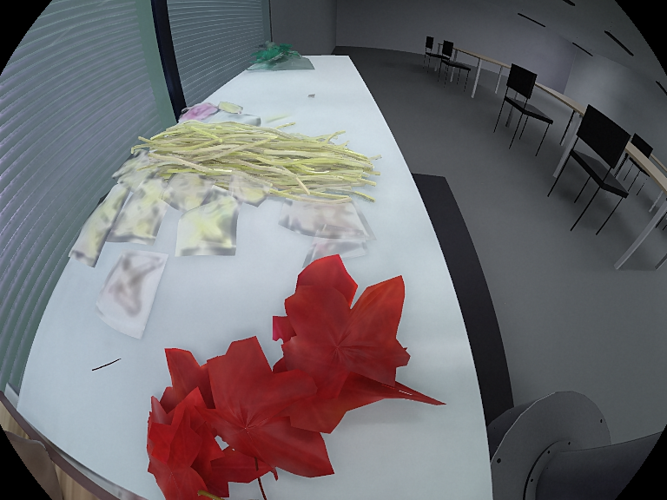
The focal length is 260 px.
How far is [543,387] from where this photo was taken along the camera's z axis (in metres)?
0.738

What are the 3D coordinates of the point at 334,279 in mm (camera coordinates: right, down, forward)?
(1, 22, 192)

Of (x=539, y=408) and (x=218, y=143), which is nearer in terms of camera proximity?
(x=218, y=143)

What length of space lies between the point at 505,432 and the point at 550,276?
3.655ft

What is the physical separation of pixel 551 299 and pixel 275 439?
1.506 meters

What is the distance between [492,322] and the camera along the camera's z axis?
0.960 m

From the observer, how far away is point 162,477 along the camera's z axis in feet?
0.319

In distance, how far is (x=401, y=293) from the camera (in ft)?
0.623

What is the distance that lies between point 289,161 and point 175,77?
22.92 inches

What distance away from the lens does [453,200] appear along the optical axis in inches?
58.62

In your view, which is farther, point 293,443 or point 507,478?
point 507,478

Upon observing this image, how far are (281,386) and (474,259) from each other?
128.7 centimetres

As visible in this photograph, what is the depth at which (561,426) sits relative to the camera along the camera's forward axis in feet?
1.259

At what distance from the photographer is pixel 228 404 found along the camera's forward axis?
0.397 ft

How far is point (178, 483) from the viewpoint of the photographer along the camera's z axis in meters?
0.091

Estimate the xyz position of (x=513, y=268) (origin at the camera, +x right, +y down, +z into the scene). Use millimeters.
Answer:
(961, 100, 1150)

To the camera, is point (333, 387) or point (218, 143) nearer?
point (333, 387)

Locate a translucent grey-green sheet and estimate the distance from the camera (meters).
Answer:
(286, 59), 0.831 meters
